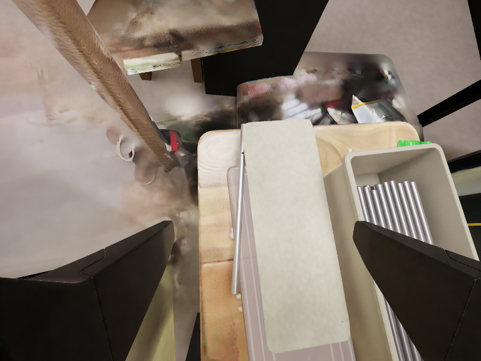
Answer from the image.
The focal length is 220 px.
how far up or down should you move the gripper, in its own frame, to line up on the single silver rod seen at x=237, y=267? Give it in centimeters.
11.3 centimetres down
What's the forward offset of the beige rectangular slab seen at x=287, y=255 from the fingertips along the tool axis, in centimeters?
approximately 11.9 centimetres
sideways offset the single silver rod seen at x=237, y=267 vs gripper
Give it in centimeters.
1.6 centimetres to the left
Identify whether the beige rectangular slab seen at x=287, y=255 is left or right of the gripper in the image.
right
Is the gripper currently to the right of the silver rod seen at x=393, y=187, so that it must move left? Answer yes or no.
no
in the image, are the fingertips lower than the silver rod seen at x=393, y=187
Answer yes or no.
yes
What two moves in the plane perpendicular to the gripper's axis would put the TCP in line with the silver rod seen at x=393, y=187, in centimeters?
15.8 centimetres to the right, 2.6 centimetres down
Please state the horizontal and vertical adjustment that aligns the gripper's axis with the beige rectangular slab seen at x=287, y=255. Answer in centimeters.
4.0 centimetres to the right, 9.9 centimetres down
